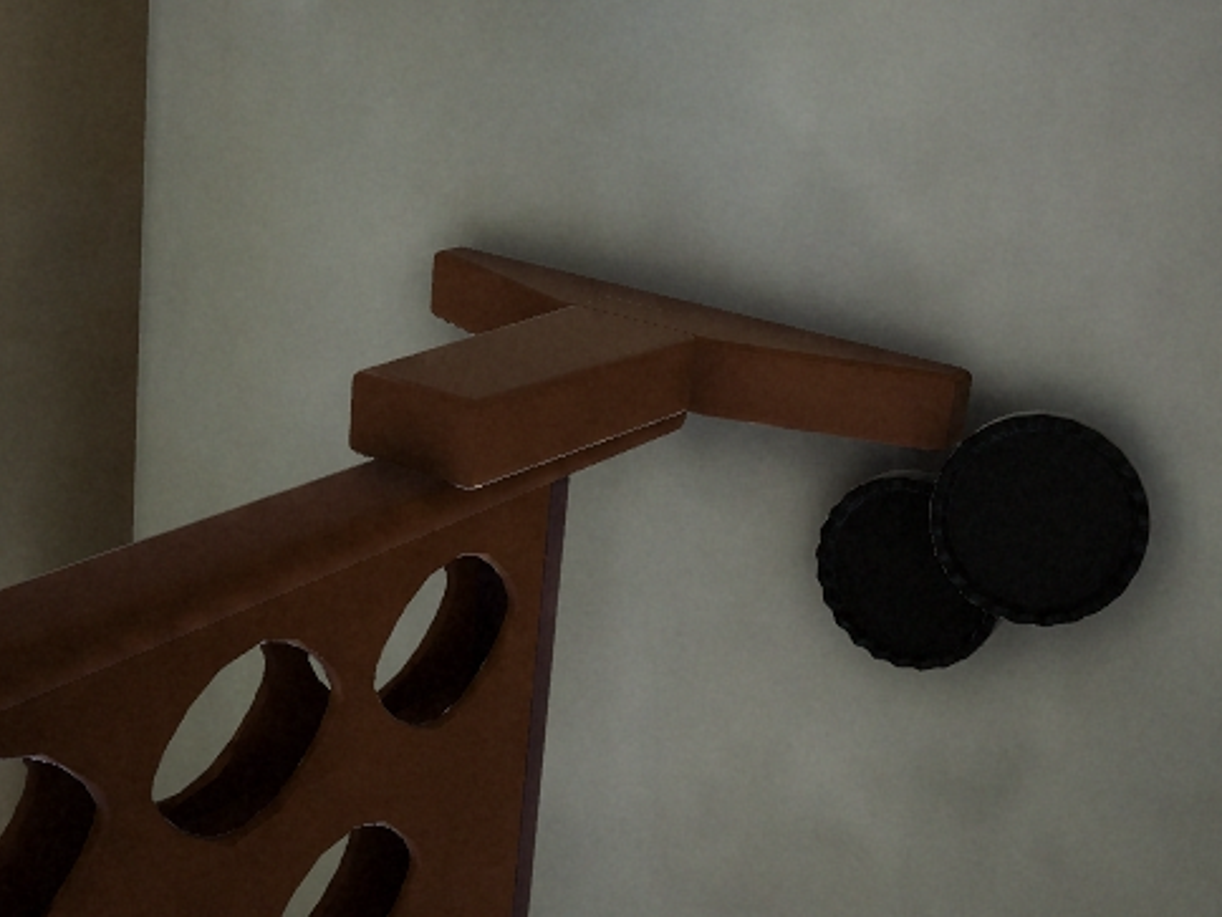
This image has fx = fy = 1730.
1. To pick up the black circular disc at x=1031, y=544, how wide is it across?
3.1 cm
2. Compare the black circular disc at x=1031, y=544 with the brown game rack: which one is closer to the camera?
The brown game rack
3. The black circular disc at x=1031, y=544 from the brown game rack at x=61, y=683, distance?
14.1 cm
